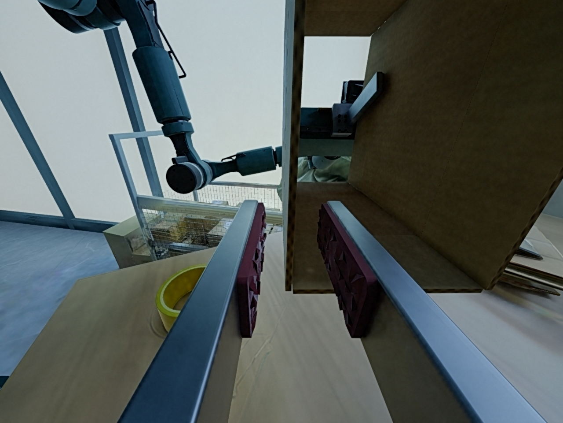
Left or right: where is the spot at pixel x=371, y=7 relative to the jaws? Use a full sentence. Aligning the TCP with the spot at pixel x=371, y=7 requires a shift to the right.
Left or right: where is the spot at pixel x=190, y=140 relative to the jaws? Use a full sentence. Aligning the TCP with the spot at pixel x=190, y=140 requires a shift to the left.
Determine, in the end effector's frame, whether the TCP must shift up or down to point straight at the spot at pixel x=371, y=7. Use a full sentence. To aim directly at the spot at pixel x=371, y=7, the end effector must shift, in its own frame, up.
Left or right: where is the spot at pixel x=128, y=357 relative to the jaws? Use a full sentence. Aligning the TCP with the spot at pixel x=128, y=357 requires a shift to the left.
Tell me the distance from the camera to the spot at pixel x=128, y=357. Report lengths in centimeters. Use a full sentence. The spot at pixel x=128, y=357 sits 21.6 centimetres from the camera.
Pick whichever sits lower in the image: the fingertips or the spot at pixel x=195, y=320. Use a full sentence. In the image, the spot at pixel x=195, y=320 appears lower than the fingertips.
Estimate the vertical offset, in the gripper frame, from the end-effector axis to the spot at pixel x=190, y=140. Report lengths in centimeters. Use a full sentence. The up/down move of the end effector in its own frame that lines it up with the spot at pixel x=190, y=140 is 1.1 centimetres up.
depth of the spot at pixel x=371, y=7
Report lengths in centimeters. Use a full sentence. Seen from the camera, the spot at pixel x=371, y=7 lies at a depth of 15.0 centimetres.
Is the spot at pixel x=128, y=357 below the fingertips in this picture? Yes.
